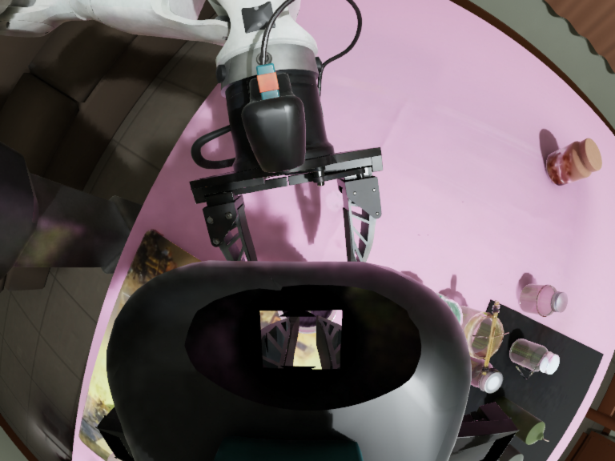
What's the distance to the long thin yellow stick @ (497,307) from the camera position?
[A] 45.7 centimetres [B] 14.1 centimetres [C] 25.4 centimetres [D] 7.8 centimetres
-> C
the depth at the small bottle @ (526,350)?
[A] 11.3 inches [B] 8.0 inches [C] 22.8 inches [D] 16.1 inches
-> A
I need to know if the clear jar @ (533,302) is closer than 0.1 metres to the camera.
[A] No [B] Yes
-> A
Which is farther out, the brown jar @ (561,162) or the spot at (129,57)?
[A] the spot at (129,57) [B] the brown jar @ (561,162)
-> A
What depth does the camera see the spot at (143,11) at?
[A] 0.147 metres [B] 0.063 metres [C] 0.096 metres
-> A
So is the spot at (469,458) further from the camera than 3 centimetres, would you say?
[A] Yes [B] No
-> A
